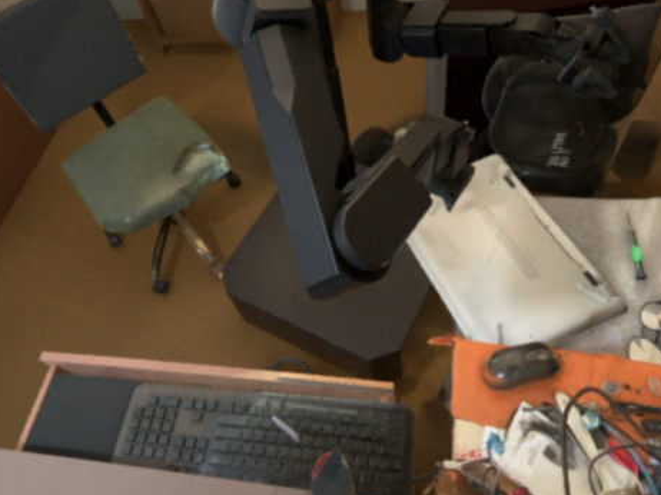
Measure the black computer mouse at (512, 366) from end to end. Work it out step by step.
Real size ≈ 10.2 cm
Endpoints: (480, 376), (555, 355)
Size in pixels = √((555 − 480)² + (376 − 355)²) = 78 px
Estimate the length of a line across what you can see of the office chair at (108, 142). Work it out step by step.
Real size ≈ 42.7 cm
Endpoints: (65, 173), (169, 100)
Size in pixels = √((169 − 65)² + (173 − 100)²) = 127 px
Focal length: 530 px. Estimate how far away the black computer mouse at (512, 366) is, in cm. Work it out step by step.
Distance from the camera = focal length × real size ÷ size in pixels = 530 × 10.2 ÷ 78 = 69.3 cm
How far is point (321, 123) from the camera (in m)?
0.641
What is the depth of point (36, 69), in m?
1.580
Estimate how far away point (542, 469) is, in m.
0.621
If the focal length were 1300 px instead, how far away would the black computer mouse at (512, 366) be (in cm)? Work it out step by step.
Distance from the camera = focal length × real size ÷ size in pixels = 1300 × 10.2 ÷ 78 = 170.0 cm
